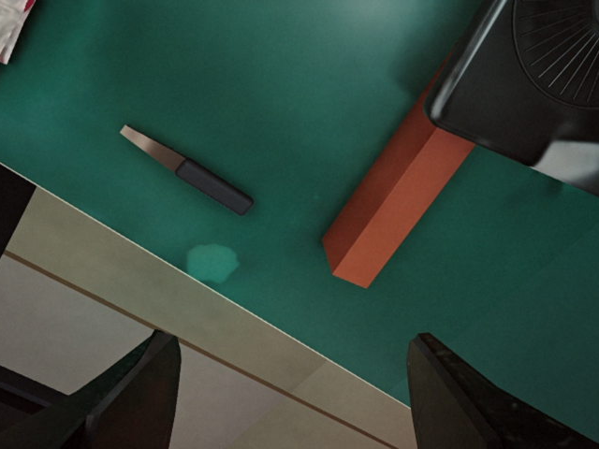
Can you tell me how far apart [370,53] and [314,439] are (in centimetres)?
147.0

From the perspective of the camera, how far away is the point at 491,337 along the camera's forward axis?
1.476 ft

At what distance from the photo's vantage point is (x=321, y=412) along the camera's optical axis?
5.172 feet

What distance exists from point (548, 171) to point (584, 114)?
3.3 cm

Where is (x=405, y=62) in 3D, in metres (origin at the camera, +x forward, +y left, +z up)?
(0.327, -0.058, 0.088)

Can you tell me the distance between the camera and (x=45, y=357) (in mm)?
1364

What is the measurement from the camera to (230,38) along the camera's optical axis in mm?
310

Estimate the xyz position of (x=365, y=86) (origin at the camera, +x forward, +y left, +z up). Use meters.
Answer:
(0.332, -0.036, 0.076)

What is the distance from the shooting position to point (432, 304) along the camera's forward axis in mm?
425

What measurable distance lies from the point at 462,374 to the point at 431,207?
0.905 feet

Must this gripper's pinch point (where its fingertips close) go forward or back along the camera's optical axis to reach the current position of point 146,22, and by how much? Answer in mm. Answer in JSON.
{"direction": "forward", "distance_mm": 159}

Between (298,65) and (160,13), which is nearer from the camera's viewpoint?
(160,13)

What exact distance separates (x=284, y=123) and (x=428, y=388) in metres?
0.235

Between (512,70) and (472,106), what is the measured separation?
0.078 ft

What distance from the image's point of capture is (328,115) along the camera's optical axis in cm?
33.9

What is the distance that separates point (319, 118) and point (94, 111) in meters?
0.121

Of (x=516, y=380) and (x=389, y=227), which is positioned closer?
(x=389, y=227)

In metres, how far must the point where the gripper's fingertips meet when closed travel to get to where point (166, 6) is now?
0.214

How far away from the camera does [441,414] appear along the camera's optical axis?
113mm

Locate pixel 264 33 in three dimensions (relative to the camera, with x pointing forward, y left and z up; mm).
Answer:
(310, 18, 98)

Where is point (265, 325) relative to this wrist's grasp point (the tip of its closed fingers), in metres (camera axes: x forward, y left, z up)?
(1.251, 0.076, -0.209)

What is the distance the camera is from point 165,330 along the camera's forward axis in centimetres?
136.3

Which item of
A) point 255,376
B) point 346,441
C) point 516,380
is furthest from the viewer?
point 346,441

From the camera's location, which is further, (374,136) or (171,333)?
(171,333)

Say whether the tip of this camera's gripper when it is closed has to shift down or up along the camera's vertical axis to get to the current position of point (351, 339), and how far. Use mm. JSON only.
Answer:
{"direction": "down", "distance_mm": 58}

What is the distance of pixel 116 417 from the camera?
99 millimetres

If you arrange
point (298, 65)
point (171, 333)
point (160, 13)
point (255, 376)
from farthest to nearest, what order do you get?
point (255, 376) > point (171, 333) > point (298, 65) > point (160, 13)
